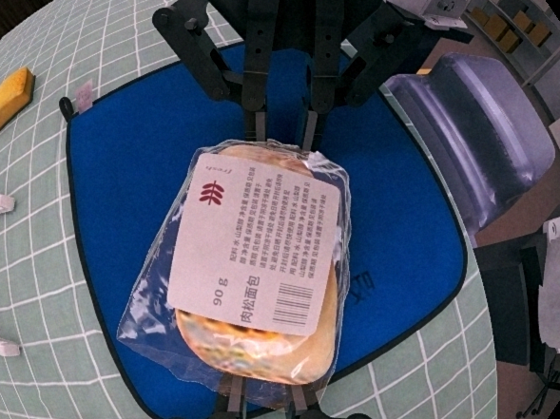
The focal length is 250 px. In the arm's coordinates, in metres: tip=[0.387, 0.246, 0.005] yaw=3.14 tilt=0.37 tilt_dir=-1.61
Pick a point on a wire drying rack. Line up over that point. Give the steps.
Wire drying rack: at (2, 200)
Spot straight below the gripper: (263, 369)
Offset right in the image ≈ -0.254 m
Offset up in the image ≈ 0.111 m
Image right, in the arm's axes = (cos(yaw), sin(yaw)) = (cos(3.14), sin(3.14)) = (-1.000, 0.002)
Image up, in the arm's axes = (-sin(yaw), cos(yaw)) = (-0.002, -1.000)
Move = offset right × image right + offset up × image up = -0.254 × (-1.000, 0.002) + 0.111 × (-0.002, -1.000) = (0.254, -0.112) m
Target = tip + move = (0.387, 0.246) + (0.254, -0.112) = (0.641, 0.134) m
Distance to move = √(0.254² + (-0.112)²) = 0.278 m
Lined up already (within 0.02 m)? 0.278 ≥ 0.02, so no
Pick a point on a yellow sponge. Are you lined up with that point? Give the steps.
Yellow sponge: at (22, 96)
Spot straight below the gripper: (263, 369)
Offset right in the image ≈ -0.299 m
Offset up in the image ≈ 0.250 m
Image right, in the arm's axes = (cos(yaw), sin(yaw)) = (cos(3.14), sin(3.14)) = (-1.000, 0.002)
Image up, in the arm's axes = (-sin(yaw), cos(yaw)) = (-0.002, -1.000)
Move = offset right × image right + offset up × image up = -0.299 × (-1.000, 0.002) + 0.250 × (-0.002, -1.000) = (0.298, -0.251) m
Target = tip + move = (0.387, 0.246) + (0.298, -0.251) = (0.685, -0.005) m
Distance to move = √(0.298² + (-0.251)²) = 0.390 m
Lined up (within 0.02 m)? 0.390 ≥ 0.02, so no
